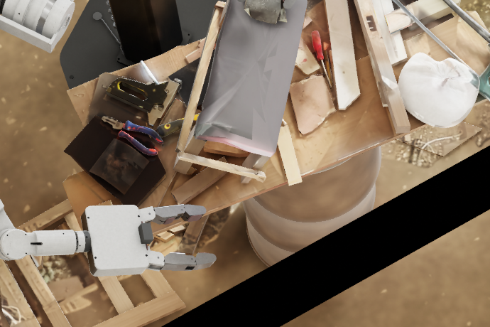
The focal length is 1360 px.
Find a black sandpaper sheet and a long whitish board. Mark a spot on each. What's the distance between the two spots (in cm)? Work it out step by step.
Black sandpaper sheet: at (114, 169), depth: about 329.4 cm
Long whitish board: at (349, 84), depth: about 336.2 cm
Difference in the image plane: about 61.1 cm
Depth difference = 336.2 - 329.4 = 6.8 cm
Distance = sqrt(difference in the image plane^2 + depth difference^2) = sqrt(61.1^2 + 6.8^2) = 61.5 cm
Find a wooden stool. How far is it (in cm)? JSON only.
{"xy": [246, 103], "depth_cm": 305.6}
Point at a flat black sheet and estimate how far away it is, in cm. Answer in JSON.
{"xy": [96, 138], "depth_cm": 335.3}
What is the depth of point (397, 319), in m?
4.154
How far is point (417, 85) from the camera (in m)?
3.321
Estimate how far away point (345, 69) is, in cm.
337.9
